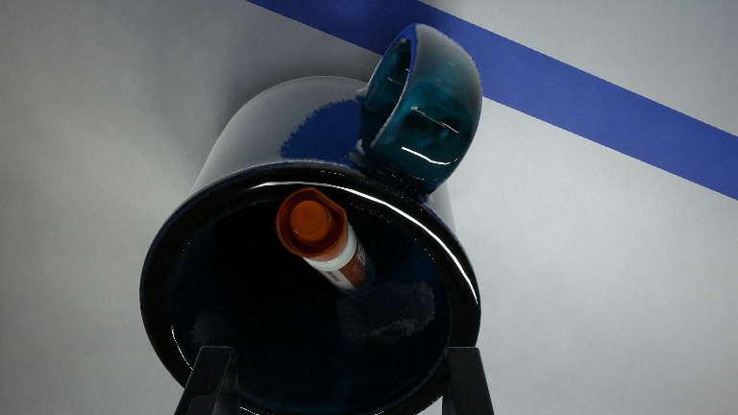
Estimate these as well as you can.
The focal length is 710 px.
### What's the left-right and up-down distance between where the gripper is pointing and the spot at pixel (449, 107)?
29 mm to the right; 42 mm up

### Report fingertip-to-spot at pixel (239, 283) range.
130 mm

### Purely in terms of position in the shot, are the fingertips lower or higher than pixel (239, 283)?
lower

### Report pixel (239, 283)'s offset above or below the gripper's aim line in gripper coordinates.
41 mm down

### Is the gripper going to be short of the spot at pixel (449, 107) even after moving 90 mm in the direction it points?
no

